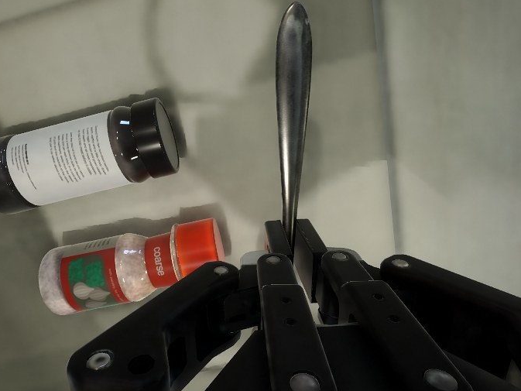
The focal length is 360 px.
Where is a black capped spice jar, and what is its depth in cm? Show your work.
Pixel: (111, 144)
Endpoints: (47, 127), (66, 198)
Size in the image = sqrt((66 - 47)^2 + (198 - 127)^2) = 73 px
True size: about 4.1 cm
Depth = focal length * true size / size in the image = 360 * 4.1 / 73 = 20.2 cm
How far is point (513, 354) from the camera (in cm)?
8.7
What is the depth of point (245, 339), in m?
0.290
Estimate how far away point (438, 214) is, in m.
0.193
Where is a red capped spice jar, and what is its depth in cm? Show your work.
Pixel: (93, 263)
Endpoints: (38, 285), (178, 258)
Size in the image = sqrt((178 - 38)^2 + (285 - 258)^2) = 143 px
True size: about 8.8 cm
Depth = focal length * true size / size in the image = 360 * 8.8 / 143 = 22.2 cm
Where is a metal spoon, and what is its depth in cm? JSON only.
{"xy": [298, 58], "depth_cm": 13.4}
